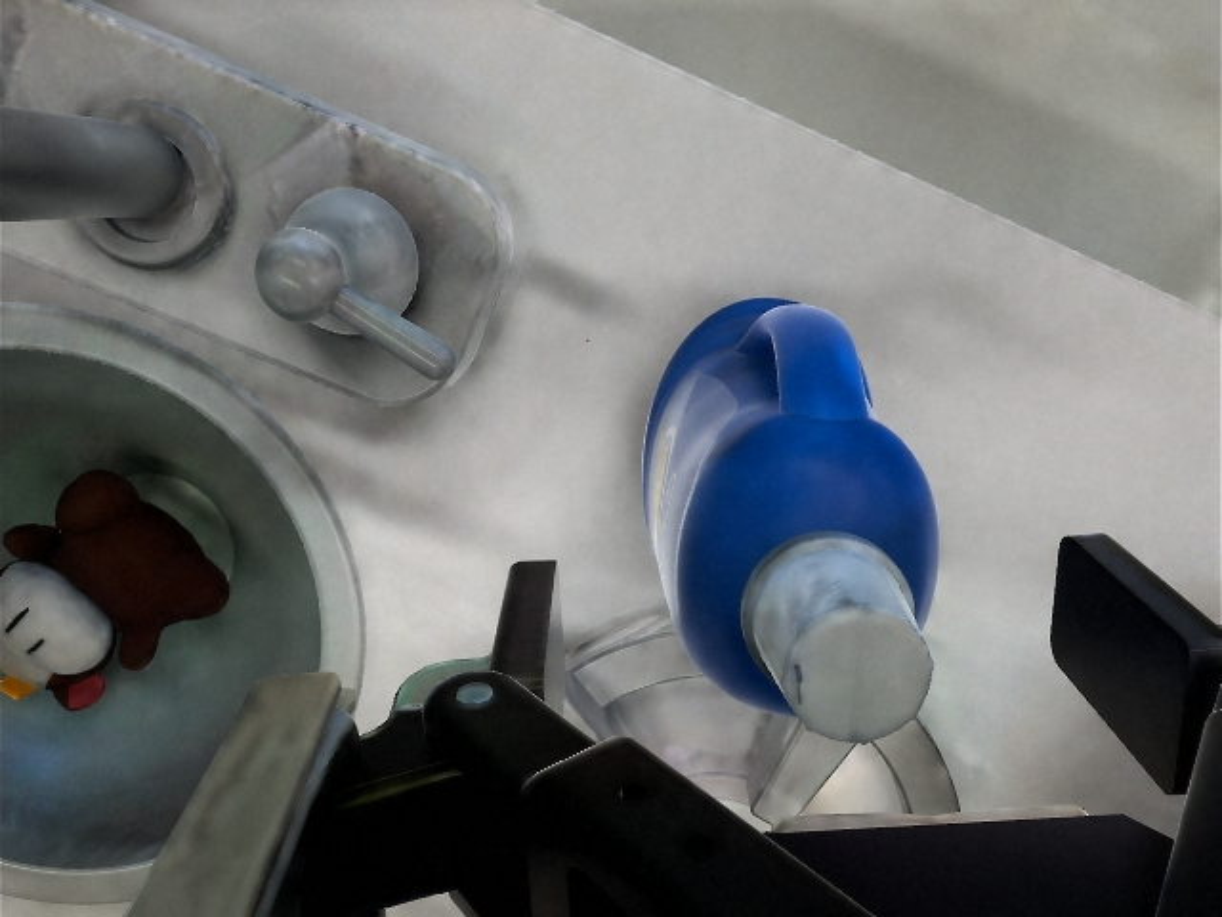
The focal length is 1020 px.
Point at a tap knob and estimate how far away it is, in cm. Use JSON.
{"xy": [327, 283], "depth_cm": 18.1}
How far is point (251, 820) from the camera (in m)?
0.090
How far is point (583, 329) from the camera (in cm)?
24.7
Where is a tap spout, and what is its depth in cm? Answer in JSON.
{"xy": [41, 188], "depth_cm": 17.0}
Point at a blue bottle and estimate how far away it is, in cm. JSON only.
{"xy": [797, 423], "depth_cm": 15.7}
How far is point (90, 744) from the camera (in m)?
0.315
